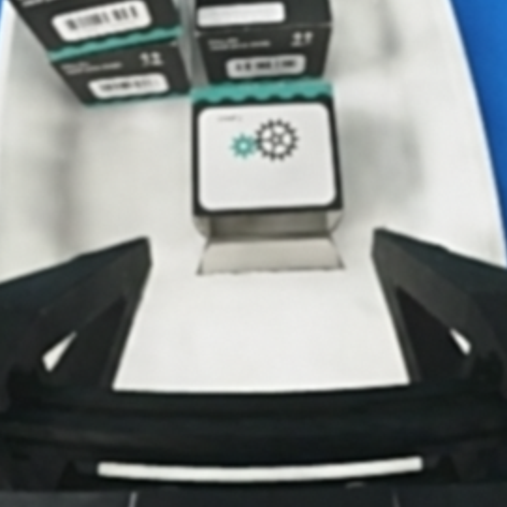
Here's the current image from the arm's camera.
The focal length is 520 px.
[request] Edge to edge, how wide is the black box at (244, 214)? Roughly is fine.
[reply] 6 centimeters.
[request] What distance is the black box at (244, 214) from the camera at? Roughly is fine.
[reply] 20 centimeters.
